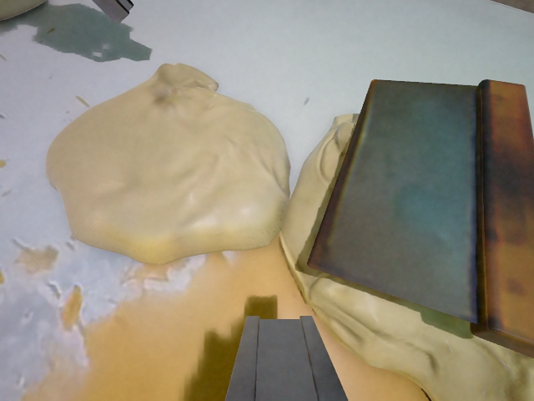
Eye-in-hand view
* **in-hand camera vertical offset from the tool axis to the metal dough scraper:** 5.6 centimeters up
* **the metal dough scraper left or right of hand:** right
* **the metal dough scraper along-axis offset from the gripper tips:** 9.2 centimeters
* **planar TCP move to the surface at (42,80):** 29.5 centimeters left and 17.2 centimeters up
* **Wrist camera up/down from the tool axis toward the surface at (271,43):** up
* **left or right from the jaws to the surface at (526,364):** right
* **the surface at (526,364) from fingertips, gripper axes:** 14.5 centimeters right, 5.3 centimeters down and 5.7 centimeters forward
